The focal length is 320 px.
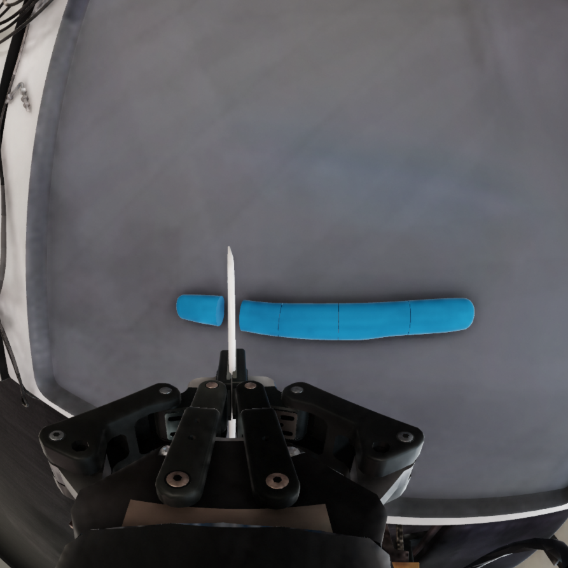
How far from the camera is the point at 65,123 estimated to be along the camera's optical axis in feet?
0.89

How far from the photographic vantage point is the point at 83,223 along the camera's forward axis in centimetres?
29.5

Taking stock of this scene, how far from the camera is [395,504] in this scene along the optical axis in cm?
30.6

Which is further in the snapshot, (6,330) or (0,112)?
(6,330)

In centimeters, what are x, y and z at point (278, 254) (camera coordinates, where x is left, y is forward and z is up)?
(0.4, 26.8, 2.4)

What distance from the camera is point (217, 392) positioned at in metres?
0.12

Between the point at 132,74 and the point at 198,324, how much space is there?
26.3 centimetres

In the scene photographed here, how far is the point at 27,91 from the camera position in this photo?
0.891ft

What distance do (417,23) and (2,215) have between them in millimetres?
531

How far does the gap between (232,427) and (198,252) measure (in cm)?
17.2

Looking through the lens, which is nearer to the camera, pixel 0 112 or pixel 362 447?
pixel 362 447

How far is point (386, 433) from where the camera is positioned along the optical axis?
9.5 centimetres

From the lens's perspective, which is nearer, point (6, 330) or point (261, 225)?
point (261, 225)

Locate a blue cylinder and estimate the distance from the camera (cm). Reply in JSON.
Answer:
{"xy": [441, 315], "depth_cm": 23.6}

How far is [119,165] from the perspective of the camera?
0.892 feet

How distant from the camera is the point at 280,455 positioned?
8.2cm

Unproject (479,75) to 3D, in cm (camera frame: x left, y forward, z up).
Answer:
(-17.9, 20.0, 16.8)

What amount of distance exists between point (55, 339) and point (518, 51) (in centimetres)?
62.0
